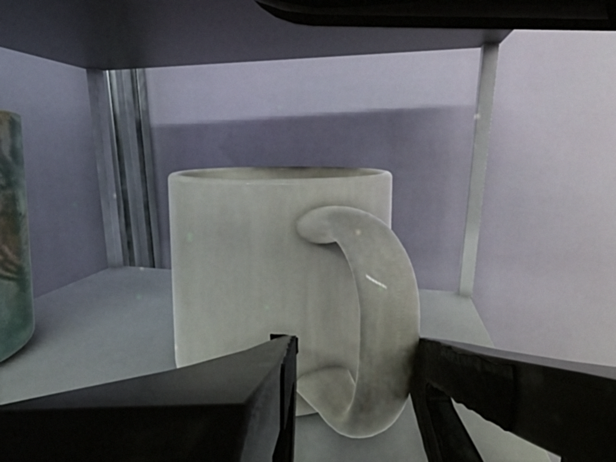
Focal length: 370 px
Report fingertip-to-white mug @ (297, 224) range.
Roughly 4.5 centimeters
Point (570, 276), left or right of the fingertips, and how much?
20.7 centimeters right
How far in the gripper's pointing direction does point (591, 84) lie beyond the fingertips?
Roughly 19.9 centimeters
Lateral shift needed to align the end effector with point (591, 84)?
20.2 centimeters right
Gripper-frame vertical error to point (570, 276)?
3.5 centimeters down
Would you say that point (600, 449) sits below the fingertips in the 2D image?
Yes
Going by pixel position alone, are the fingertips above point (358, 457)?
Yes
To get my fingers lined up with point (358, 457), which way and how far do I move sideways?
0.4 centimeters right
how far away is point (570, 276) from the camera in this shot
Roughly 30.9 centimeters
